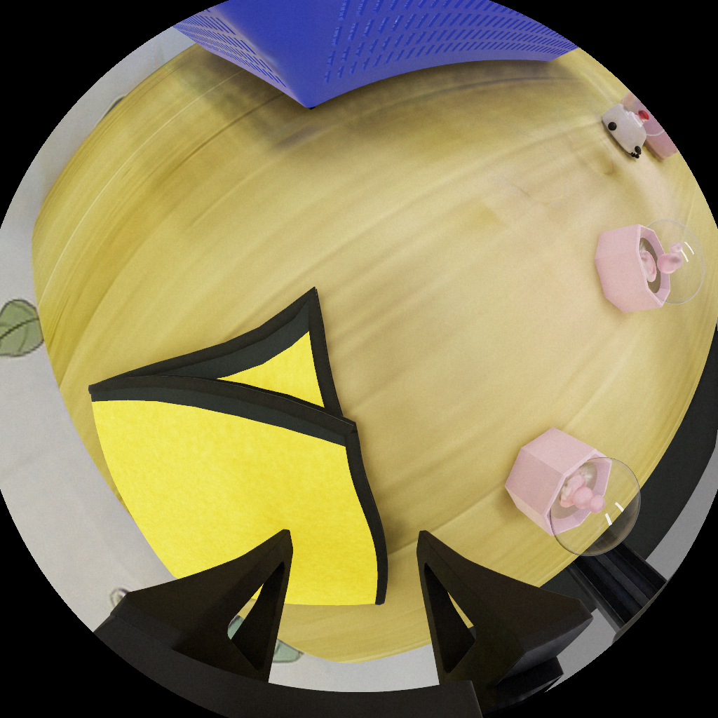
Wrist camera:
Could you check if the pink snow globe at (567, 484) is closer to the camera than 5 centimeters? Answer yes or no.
No

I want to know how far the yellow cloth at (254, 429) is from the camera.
Around 9 centimeters

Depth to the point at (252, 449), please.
Around 9 centimeters

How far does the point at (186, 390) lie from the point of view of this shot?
Around 9 centimeters

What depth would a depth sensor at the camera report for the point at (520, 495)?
Around 9 centimeters

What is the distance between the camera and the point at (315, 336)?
Around 10 centimeters

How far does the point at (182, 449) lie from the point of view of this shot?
Around 9 centimeters

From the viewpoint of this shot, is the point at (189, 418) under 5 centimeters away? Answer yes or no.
No

